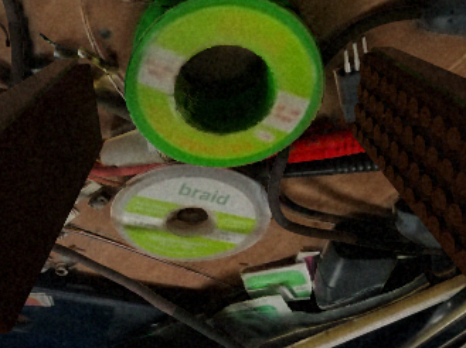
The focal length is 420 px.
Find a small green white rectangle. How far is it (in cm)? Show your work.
Location: (275, 280)
Edge pixels: (245, 288), (311, 280)
Apparent size = √((311 - 245)² + (288 - 280)²) = 66 px
True size ≈ 2.8 cm
Depth = focal length · true size / apparent size = 420 · 2.8 / 66 = 17.8 cm
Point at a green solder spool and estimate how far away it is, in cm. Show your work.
Location: (272, 30)
Edge pixels: (130, 114), (307, 26)
Apparent size = √((307 - 130)² + (114 - 26)²) = 198 px
True size ≈ 4.7 cm
Depth = focal length · true size / apparent size = 420 · 4.7 / 198 = 10.0 cm
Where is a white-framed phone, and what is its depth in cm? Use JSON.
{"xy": [353, 344], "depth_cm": 16.2}
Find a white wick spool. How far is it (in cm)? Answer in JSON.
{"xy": [146, 228], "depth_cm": 14.6}
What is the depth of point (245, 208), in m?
0.141
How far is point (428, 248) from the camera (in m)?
0.156
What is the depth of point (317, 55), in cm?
9.6
